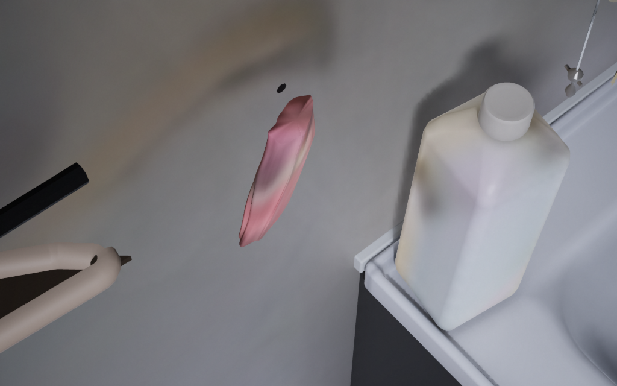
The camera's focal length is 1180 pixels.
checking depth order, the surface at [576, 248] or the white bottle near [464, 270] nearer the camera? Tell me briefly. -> Looks like the white bottle near [464, 270].
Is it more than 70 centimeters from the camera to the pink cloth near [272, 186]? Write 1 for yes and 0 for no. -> 0
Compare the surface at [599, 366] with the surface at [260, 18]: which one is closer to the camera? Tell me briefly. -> Closer: the surface at [260, 18]
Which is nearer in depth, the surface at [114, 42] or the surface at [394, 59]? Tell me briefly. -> That's the surface at [114, 42].
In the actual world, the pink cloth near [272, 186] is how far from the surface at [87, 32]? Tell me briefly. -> 12 centimeters
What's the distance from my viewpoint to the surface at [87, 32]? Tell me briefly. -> Its depth is about 57 centimeters.
